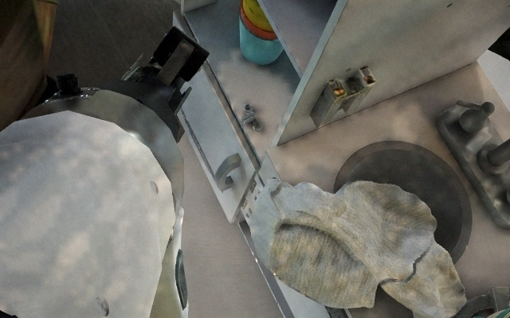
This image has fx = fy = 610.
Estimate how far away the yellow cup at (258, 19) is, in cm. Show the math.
True span ≈ 4.4 cm
Edge pixels: (243, 5), (270, 30)
Span in the image = √((270 - 243)² + (30 - 5)²) = 37 px
Distance = focal length × true span / span in the image = 610 × 4.4 / 37 = 72.5 cm
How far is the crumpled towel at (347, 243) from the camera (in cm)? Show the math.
True span ≈ 21.5 cm
Edge pixels: (251, 232), (450, 256)
Span in the image = √((450 - 251)² + (256 - 232)²) = 200 px
Distance = focal length × true span / span in the image = 610 × 21.5 / 200 = 65.6 cm
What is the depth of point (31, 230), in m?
0.159
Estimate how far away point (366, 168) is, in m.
0.730
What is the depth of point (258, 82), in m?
0.812
